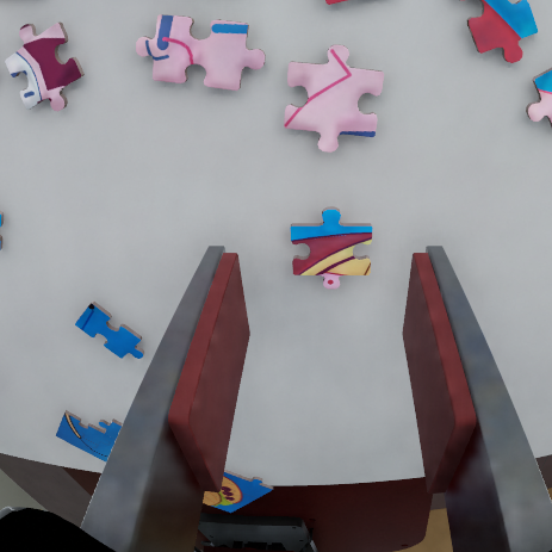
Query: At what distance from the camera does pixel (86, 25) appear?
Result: 0.083 metres.
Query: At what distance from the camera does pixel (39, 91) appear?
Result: 0.092 metres.
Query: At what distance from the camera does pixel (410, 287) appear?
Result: 0.087 metres.
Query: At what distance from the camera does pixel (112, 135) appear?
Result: 0.099 metres.
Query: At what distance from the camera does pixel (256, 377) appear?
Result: 0.145 metres.
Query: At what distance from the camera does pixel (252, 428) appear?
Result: 0.165 metres.
